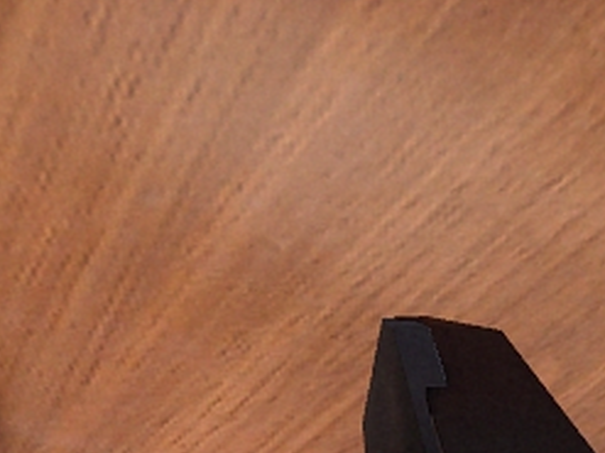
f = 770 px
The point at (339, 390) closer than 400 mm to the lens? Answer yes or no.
Yes
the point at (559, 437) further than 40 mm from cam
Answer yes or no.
Yes
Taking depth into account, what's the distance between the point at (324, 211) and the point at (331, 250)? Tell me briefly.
Somewhere around 11 mm.
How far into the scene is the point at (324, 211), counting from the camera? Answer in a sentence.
I'd estimate 162 mm.
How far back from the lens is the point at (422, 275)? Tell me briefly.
Somewhere near 175 mm.
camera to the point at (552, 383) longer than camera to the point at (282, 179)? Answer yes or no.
Yes
